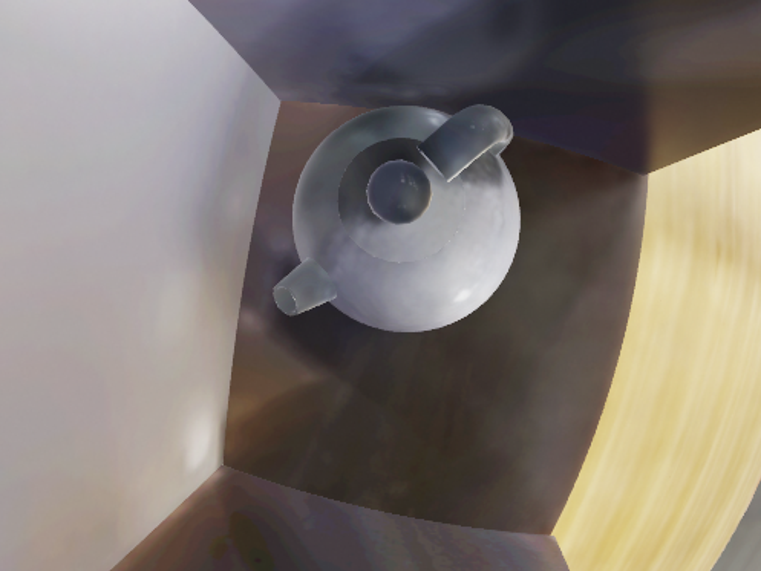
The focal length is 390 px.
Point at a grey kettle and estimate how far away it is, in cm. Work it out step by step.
Location: (351, 288)
Edges: (293, 195), (518, 230)
Span in the image = √((518 − 293)² + (230 − 195)²) = 228 px
Actual span ≈ 10.9 cm
Distance from the camera = focal length × actual span ÷ span in the image = 390 × 10.9 ÷ 228 = 18.6 cm
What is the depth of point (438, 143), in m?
0.128
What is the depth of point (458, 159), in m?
0.128
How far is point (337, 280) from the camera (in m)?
0.175
